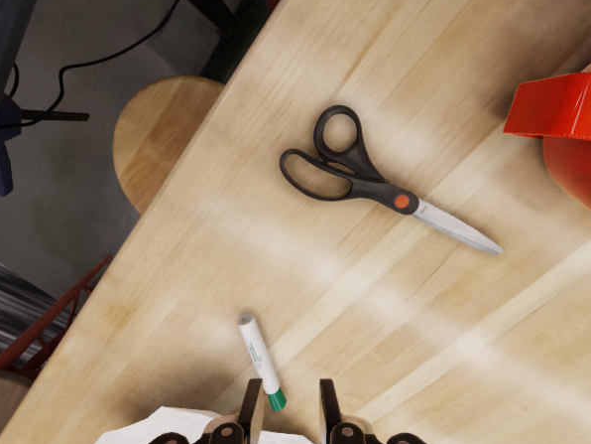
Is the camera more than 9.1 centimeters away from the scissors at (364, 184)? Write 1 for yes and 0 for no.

1

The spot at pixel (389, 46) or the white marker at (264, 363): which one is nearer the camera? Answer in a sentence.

The spot at pixel (389, 46) is in front.

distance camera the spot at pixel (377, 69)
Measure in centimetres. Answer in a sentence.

It's 20.1 centimeters away.

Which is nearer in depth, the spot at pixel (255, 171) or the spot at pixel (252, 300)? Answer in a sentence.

The closer one is the spot at pixel (255, 171).

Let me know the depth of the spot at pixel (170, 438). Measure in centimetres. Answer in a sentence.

It's about 9.6 centimeters away.

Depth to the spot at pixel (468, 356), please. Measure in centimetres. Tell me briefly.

Estimated at 27.8 centimeters.

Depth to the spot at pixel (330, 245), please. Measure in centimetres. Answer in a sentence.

It's about 24.8 centimeters away.

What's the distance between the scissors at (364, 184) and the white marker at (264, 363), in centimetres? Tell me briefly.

Roughly 20.2 centimeters.

